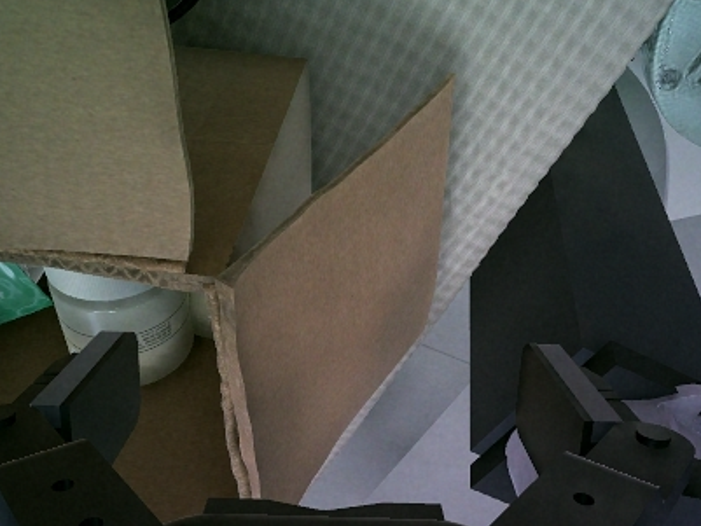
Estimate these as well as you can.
From the camera's point of view, is point (495, 353) more than 290 mm away? Return JSON. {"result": true}
From the camera's point of view, is point (121, 112) more than 96 mm away? Return JSON. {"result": true}
From the camera's point of view, is point (105, 422) more than 300 mm away? Return JSON. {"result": false}
From the camera's point of view, is point (530, 371) more than 180 mm away? Return JSON. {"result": false}
From the camera's point of view, is point (65, 109) more than 95 mm away? Return JSON. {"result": true}
